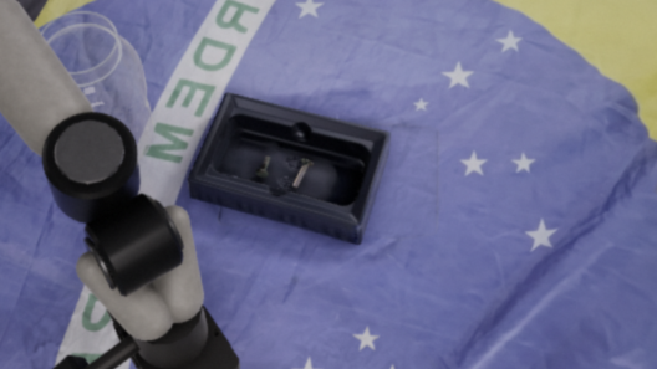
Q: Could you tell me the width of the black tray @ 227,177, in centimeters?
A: About 11.8 centimeters
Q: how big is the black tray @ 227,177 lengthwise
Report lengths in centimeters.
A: About 17.6 centimeters
